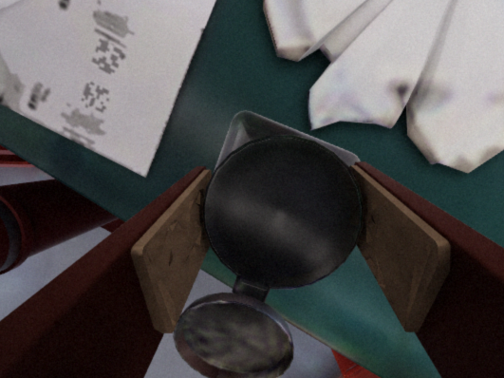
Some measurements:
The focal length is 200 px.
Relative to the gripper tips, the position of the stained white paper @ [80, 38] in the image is higher.
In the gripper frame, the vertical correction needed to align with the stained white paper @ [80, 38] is 79 mm up.
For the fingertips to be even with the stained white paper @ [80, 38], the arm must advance 137 mm.
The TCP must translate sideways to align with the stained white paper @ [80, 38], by 170 mm left.
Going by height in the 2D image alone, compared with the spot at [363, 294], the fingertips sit higher.
